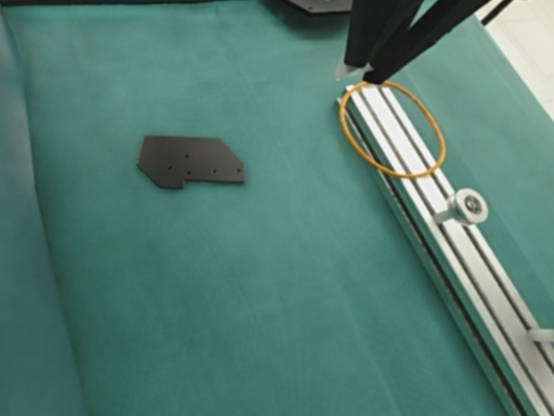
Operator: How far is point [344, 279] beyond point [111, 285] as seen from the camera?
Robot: 7.7 cm
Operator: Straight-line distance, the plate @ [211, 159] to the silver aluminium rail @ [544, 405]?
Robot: 37.2 cm
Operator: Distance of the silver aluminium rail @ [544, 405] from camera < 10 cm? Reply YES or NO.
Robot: NO
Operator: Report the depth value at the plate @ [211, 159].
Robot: 28.6 cm
